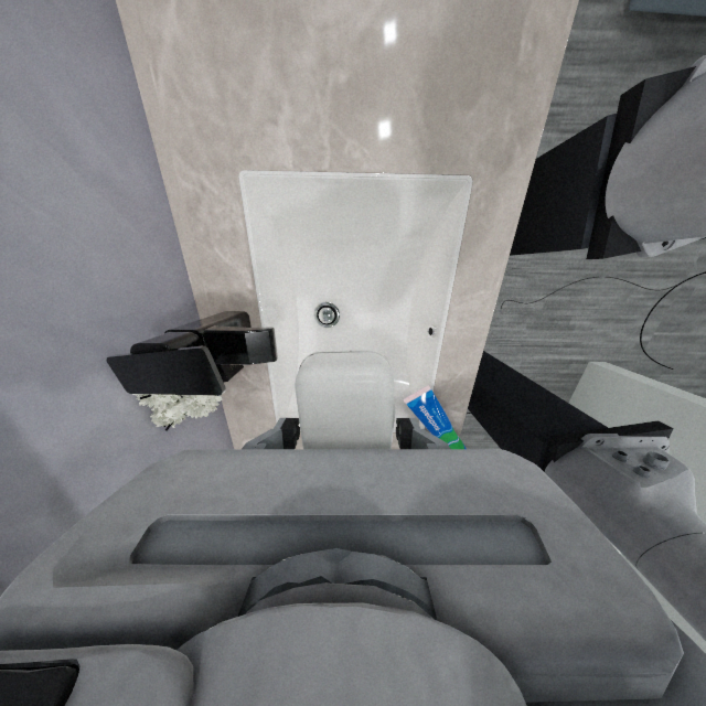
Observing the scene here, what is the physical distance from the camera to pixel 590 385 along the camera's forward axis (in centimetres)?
124.6

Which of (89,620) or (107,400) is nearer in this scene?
(89,620)

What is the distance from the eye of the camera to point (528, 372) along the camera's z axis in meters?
1.285

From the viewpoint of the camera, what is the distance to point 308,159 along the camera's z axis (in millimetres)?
270

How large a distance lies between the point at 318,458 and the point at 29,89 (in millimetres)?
360

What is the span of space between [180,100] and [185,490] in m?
0.420

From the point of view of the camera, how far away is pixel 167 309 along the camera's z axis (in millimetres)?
288

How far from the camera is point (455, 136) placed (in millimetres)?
262

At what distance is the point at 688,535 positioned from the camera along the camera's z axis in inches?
10.89

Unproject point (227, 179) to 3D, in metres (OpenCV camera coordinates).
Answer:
(-0.169, -0.234, 0.278)

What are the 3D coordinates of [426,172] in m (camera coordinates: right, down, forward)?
(0.098, -0.241, 0.276)

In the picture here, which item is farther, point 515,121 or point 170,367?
point 515,121

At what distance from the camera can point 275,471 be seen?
0.101 meters

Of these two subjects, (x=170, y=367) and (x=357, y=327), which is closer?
(x=170, y=367)

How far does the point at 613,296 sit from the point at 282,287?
170.8 cm

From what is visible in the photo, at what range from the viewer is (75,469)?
19.6cm

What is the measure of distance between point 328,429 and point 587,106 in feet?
5.192

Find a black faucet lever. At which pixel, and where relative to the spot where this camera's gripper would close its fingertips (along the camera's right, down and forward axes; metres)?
[168, 371], offset (-0.176, -0.041, 0.031)
